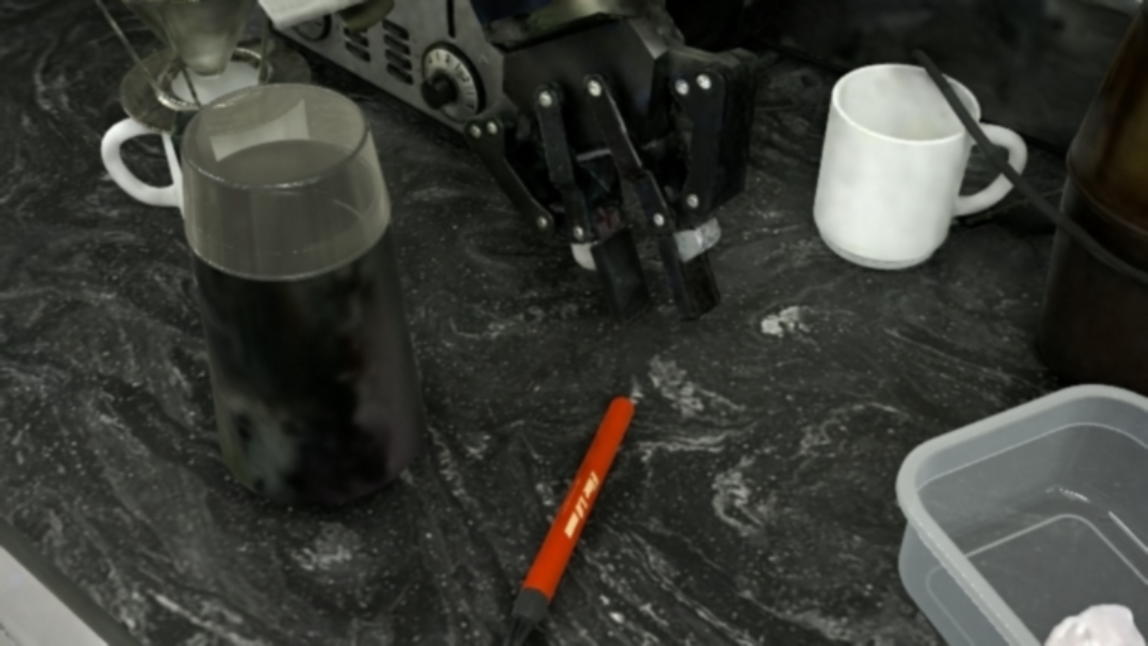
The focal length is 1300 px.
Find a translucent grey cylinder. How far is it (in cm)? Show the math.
Position in the image: (269, 193)
Edges: (182, 196), (380, 167)
Apparent size = sqrt((380 - 182)^2 + (196 - 167)^2) = 200 px
Actual size ≈ 7.8 cm
Depth = focal length * actual size / apparent size = 1300 * 7.8 / 200 = 50.7 cm
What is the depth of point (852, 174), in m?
0.69
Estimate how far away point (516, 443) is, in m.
0.63
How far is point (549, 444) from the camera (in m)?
0.63
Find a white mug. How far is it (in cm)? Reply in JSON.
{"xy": [908, 214], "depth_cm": 69.7}
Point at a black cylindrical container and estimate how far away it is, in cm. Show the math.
Position in the image: (284, 358)
Edges: (210, 383), (414, 351)
Apparent size = sqrt((414 - 210)^2 + (383 - 351)^2) = 206 px
Actual size ≈ 9.0 cm
Depth = focal length * actual size / apparent size = 1300 * 9.0 / 206 = 56.8 cm
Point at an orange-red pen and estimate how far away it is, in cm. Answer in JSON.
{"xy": [543, 574], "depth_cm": 55.5}
